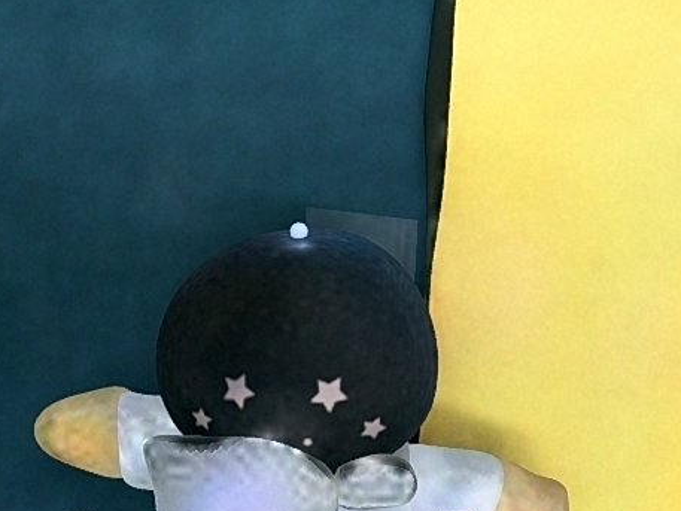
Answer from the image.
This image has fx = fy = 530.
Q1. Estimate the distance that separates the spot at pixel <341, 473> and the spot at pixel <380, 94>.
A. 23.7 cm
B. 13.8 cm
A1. B. 13.8 cm

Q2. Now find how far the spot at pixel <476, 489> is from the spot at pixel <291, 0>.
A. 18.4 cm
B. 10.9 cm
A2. A. 18.4 cm

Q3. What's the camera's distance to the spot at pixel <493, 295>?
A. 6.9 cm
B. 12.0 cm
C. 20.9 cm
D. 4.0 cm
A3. C. 20.9 cm

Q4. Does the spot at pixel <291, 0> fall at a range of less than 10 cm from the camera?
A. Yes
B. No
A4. B. No

